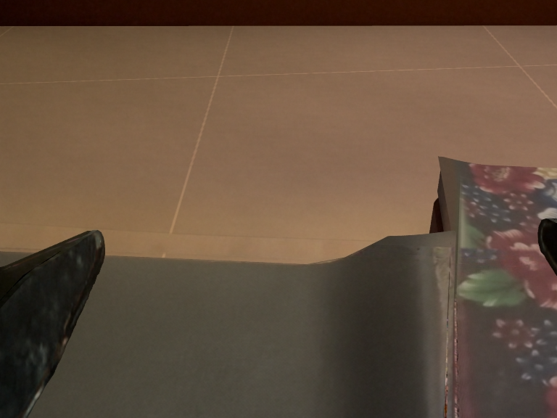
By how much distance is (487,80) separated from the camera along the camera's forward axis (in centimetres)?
134.8

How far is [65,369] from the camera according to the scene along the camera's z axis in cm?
47.7

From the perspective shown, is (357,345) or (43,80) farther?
(43,80)

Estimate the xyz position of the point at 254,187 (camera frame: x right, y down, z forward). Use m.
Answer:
(-0.044, -0.040, 1.003)

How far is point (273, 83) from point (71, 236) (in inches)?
27.49

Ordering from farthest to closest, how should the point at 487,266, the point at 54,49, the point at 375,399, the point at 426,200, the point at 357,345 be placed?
the point at 54,49 → the point at 426,200 → the point at 487,266 → the point at 357,345 → the point at 375,399

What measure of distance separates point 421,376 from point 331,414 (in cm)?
7.8

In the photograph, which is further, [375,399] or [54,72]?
[54,72]

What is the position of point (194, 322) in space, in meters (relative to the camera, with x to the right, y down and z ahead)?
(-0.081, 0.108, 0.514)

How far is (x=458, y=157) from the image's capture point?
41.61 inches

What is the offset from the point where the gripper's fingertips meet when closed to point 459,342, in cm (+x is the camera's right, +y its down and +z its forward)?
(14.4, 11.2, 32.0)

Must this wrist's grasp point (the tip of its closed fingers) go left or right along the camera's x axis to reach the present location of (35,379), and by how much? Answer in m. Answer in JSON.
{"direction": "left", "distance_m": 0.051}

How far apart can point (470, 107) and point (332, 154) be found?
379 millimetres

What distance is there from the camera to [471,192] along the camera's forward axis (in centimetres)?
65.6

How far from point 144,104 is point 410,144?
0.649 metres

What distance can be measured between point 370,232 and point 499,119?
0.503 metres

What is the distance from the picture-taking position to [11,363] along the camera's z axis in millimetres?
84

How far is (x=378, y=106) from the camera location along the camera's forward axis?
125.7 cm

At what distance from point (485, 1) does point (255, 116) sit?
2.939ft

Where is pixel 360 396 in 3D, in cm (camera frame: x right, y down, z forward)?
(6.6, 15.2, 43.8)

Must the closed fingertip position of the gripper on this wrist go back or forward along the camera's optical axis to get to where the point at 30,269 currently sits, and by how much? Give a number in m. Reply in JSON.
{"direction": "back", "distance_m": 0.042}

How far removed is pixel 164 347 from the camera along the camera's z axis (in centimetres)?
49.1

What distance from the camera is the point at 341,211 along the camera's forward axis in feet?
3.050

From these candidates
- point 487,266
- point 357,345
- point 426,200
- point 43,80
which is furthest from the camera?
point 43,80

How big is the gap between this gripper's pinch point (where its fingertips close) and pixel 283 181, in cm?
88.2

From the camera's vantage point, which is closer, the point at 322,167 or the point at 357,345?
the point at 357,345

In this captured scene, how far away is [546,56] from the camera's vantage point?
57.40 inches
